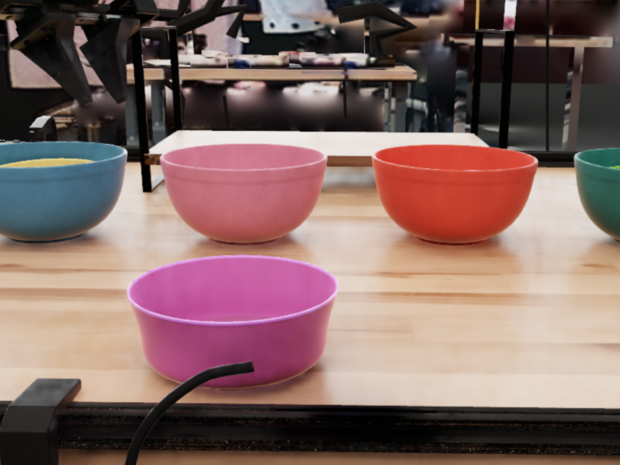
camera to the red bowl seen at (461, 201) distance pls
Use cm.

66.6

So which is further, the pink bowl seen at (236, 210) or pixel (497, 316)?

pink bowl seen at (236, 210)

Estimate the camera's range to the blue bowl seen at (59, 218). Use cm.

68.7

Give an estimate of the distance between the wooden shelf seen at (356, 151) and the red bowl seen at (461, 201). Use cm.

28.3

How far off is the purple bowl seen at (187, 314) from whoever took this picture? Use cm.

50.7

